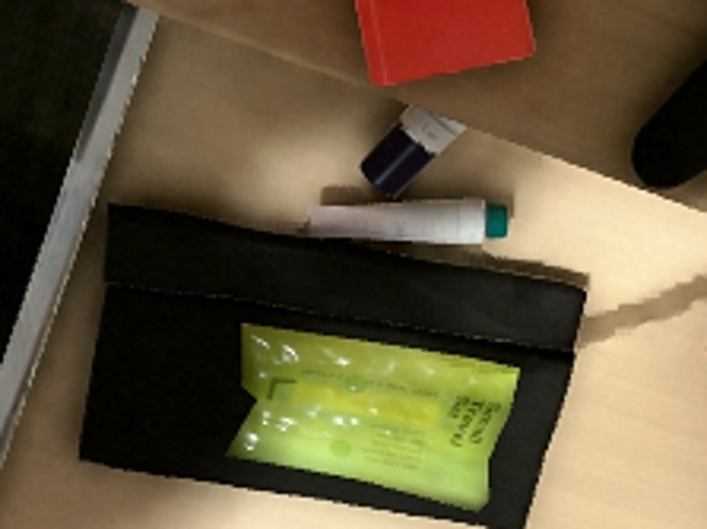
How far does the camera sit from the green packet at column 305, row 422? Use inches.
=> approximately 17.8 inches
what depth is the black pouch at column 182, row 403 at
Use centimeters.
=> approximately 45.4 centimeters
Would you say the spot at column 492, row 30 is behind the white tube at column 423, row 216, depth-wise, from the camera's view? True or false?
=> false
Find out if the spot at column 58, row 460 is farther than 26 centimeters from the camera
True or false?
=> true
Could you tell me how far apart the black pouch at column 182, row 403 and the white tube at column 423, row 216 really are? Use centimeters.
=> approximately 11.3 centimeters
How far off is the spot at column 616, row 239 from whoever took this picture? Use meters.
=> approximately 0.438 meters
